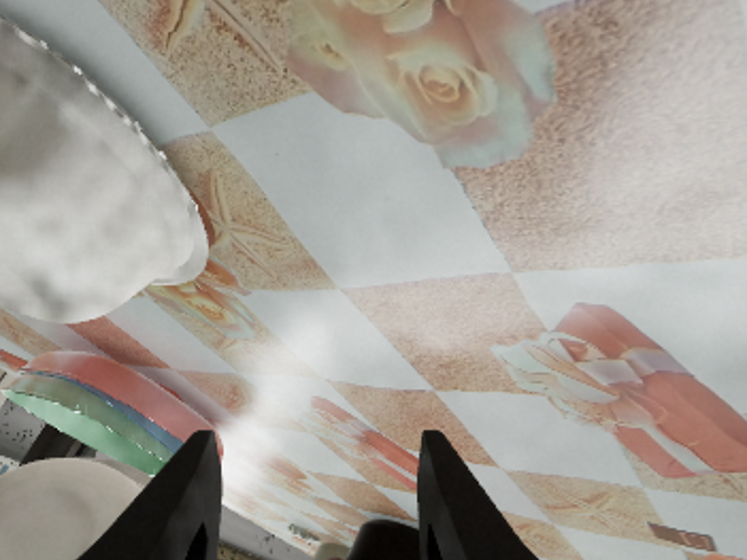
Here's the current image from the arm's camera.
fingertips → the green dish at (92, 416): 12.5 in
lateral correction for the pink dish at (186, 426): left: 3.9 in
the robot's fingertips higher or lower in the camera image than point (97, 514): higher
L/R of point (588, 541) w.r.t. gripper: right
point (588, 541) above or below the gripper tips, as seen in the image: below
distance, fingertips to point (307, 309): 5.5 in
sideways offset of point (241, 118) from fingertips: left: 0.9 in
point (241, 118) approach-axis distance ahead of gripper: 3.9 in
